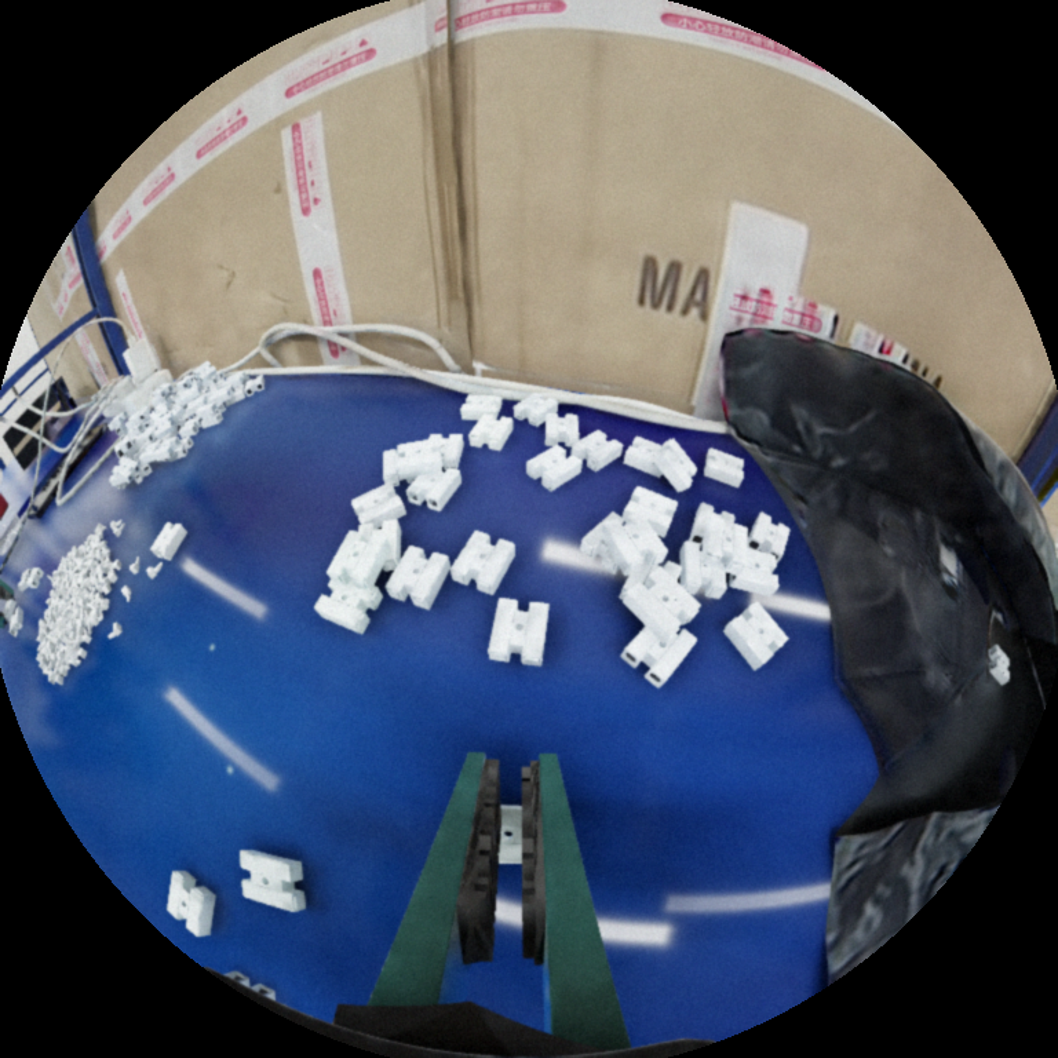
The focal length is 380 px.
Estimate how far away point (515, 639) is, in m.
0.118
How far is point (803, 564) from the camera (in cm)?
14.5
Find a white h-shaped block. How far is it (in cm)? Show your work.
Position in the image: (507, 627)
Edges: (493, 628), (545, 635)
Apparent span = √((545 − 493)² + (635 − 628)²) = 52 px
Real span ≈ 1.7 cm
Depth = focal length × real span / apparent span = 380 × 1.7 / 52 = 12.4 cm
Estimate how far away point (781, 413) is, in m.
0.180
